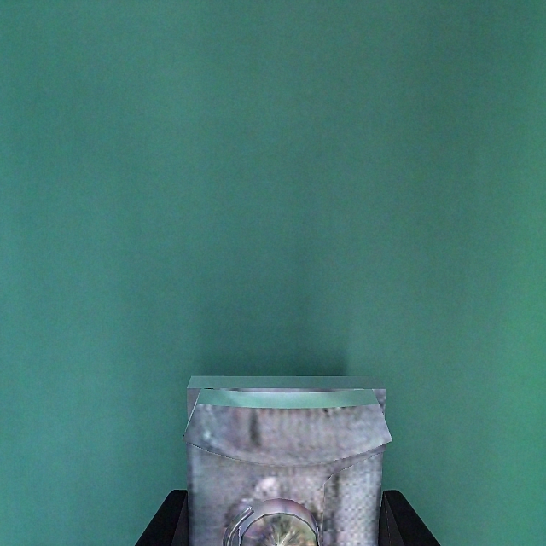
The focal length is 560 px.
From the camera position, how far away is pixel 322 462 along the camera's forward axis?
0.108 metres

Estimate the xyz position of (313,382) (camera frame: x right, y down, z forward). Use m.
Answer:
(0.008, 0.022, 0.111)

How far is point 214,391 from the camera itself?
0.349 feet

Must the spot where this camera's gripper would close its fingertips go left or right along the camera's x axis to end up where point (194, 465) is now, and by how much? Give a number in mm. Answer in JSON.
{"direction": "left", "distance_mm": 18}

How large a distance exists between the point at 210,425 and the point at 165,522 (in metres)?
0.018

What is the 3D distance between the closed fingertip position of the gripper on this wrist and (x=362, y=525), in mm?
16

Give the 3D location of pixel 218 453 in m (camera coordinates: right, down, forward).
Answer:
(-0.010, 0.033, 0.102)

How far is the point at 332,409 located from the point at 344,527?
3.0 cm

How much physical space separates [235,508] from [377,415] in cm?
3.4

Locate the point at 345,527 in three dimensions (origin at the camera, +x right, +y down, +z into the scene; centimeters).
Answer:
(1.5, 5.2, 11.3)

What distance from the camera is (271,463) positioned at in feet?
0.336

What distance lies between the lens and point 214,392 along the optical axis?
106 mm

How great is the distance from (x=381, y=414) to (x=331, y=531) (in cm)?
3.0

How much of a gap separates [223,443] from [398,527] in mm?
34

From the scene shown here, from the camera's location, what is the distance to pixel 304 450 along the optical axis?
0.102 metres

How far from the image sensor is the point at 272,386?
0.108 metres

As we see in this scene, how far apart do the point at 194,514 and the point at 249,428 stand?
2.4 cm

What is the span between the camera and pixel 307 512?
0.109 metres

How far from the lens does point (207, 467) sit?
0.352 ft

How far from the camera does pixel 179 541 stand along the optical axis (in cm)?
9.9

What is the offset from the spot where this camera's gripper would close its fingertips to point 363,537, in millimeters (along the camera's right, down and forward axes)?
(16, 6, 1)
